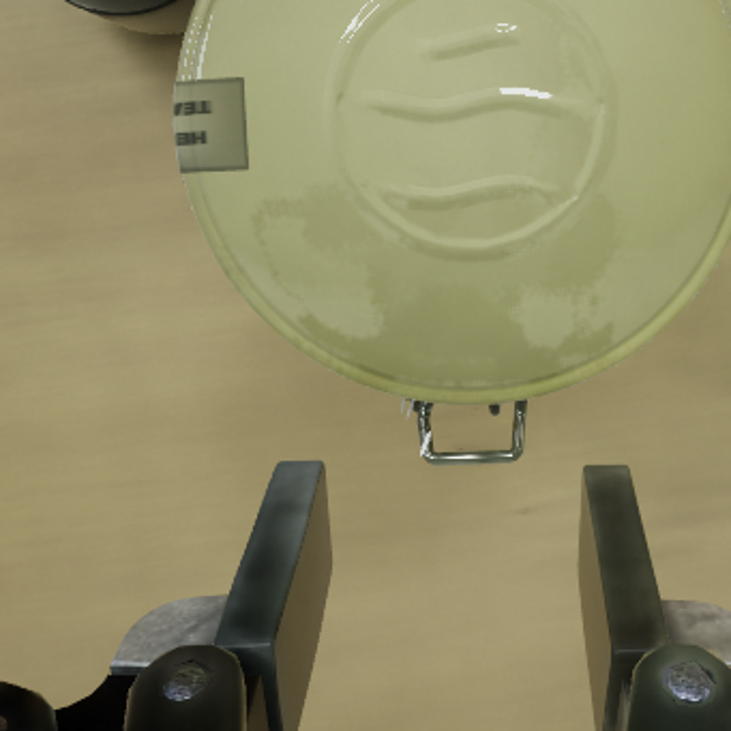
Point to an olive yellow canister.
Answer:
(489, 159)

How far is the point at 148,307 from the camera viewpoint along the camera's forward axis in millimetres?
327

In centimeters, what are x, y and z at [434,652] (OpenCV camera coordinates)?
(2.6, 10.1, 34.0)

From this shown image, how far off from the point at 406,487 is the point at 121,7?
0.18 metres

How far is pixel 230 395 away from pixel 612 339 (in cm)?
20.6

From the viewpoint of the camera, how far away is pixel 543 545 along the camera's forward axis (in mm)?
327

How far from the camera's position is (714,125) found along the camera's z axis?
13.3 centimetres

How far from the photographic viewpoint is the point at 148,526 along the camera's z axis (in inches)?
13.50

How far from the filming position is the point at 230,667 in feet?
0.35

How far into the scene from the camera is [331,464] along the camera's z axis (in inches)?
13.00

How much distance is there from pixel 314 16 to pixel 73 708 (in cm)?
9.6

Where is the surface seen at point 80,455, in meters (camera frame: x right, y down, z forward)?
(-0.097, 0.029, 0.341)

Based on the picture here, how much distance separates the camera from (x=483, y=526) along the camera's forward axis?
0.33 meters

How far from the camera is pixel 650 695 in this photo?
0.10 meters

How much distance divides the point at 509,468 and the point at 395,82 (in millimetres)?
209

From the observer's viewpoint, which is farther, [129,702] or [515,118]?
[515,118]

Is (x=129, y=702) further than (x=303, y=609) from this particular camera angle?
No
